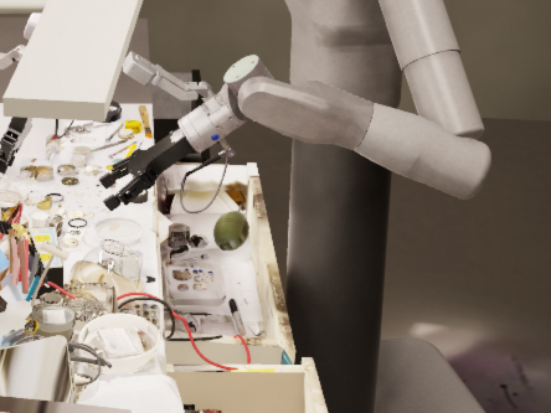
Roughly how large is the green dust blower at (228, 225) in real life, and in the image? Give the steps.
Physical size ≈ 6.5 cm
Edge pixels: (223, 214), (239, 246)
Apparent size = √((239 - 223)² + (246 - 214)²) = 36 px
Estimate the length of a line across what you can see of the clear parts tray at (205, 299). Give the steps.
Physical size ≈ 9.9 cm
Edge pixels: (166, 284), (224, 284)
Apparent size = 224 - 166 = 58 px
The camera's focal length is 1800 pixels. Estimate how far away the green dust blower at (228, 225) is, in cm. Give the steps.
Distance from the camera = focal length × physical size / apparent size = 1800 × 6.5 / 36 = 325.0 cm
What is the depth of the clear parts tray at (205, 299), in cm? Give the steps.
Distance from the camera = focal length × physical size / apparent size = 1800 × 9.9 / 58 = 307.2 cm
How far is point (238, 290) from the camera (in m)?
3.045
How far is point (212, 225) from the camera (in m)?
3.271
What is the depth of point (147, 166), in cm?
256.3
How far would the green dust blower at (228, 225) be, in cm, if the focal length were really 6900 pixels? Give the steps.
Distance from the camera = focal length × physical size / apparent size = 6900 × 6.5 / 36 = 1245.8 cm
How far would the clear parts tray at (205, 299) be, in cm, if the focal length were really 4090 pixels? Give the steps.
Distance from the camera = focal length × physical size / apparent size = 4090 × 9.9 / 58 = 698.1 cm
